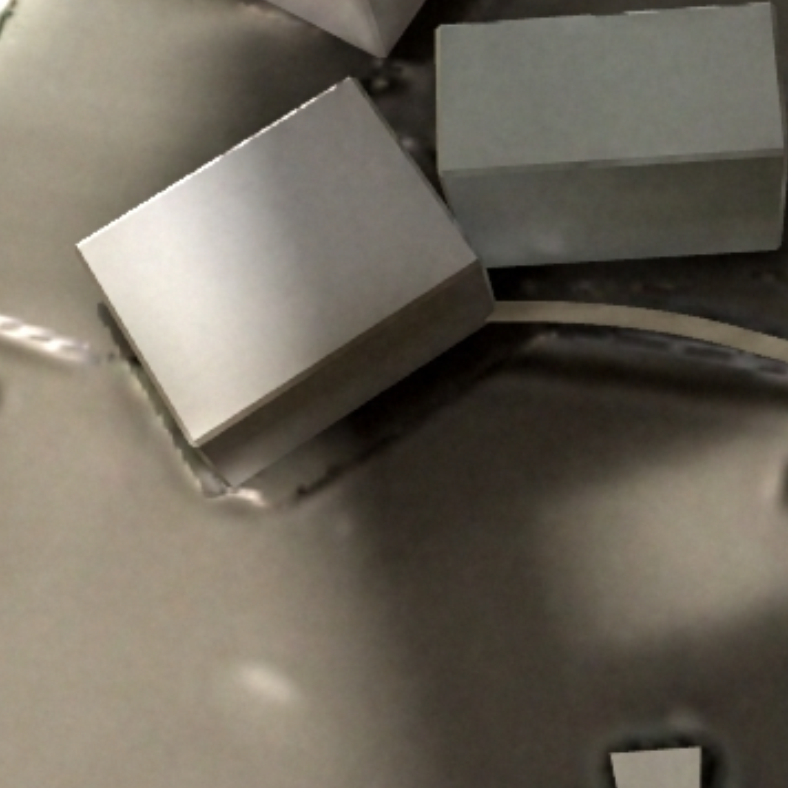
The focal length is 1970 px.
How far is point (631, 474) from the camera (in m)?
0.213
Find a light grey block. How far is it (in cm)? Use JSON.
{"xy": [240, 313], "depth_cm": 20.5}
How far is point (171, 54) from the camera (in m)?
0.239
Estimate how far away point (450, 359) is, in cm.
22.0
